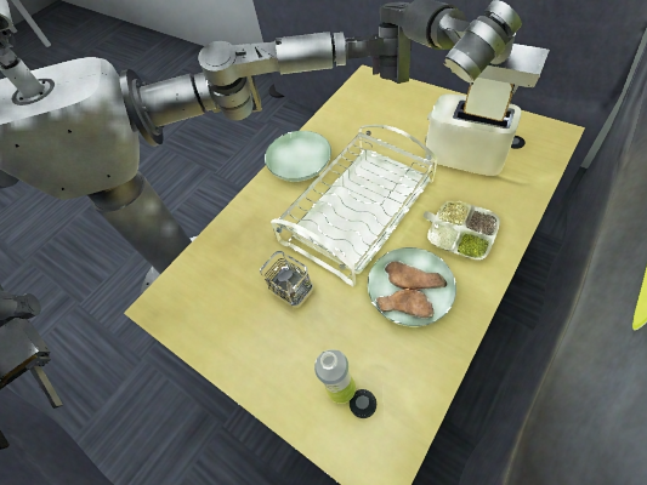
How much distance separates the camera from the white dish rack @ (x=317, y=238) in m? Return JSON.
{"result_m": 0.901}
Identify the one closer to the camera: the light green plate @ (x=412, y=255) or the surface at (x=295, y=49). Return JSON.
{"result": "surface at (x=295, y=49)"}
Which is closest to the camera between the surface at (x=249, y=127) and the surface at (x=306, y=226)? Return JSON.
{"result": "surface at (x=306, y=226)"}
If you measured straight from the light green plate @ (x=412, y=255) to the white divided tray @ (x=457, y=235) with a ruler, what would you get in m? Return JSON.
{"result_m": 0.131}
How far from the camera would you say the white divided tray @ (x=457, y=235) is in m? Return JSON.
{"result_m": 1.003}
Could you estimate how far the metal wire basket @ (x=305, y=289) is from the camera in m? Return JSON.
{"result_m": 0.974}
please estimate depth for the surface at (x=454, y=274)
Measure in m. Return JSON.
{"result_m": 0.959}
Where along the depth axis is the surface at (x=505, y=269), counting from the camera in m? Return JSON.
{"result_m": 0.950}
